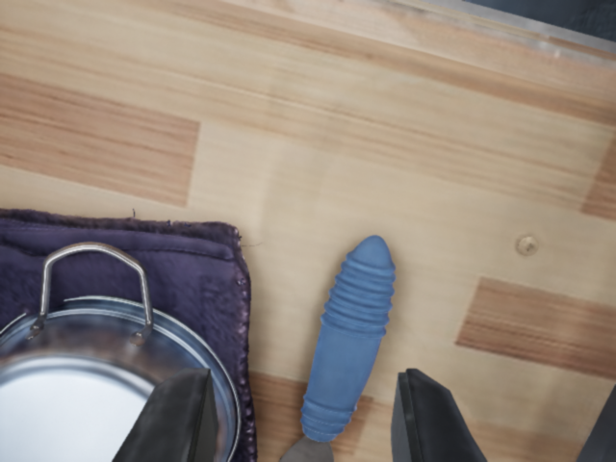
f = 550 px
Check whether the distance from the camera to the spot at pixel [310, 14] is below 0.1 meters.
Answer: Nope.
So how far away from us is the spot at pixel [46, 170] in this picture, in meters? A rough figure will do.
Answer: Approximately 0.18 meters.
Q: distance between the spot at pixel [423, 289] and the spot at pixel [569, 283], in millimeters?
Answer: Approximately 52 millimeters.
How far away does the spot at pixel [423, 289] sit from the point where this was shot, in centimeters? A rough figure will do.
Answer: Approximately 20 centimeters.
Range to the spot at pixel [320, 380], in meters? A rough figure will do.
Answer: Approximately 0.20 meters.
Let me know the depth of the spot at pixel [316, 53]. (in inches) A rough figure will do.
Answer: Approximately 7 inches.
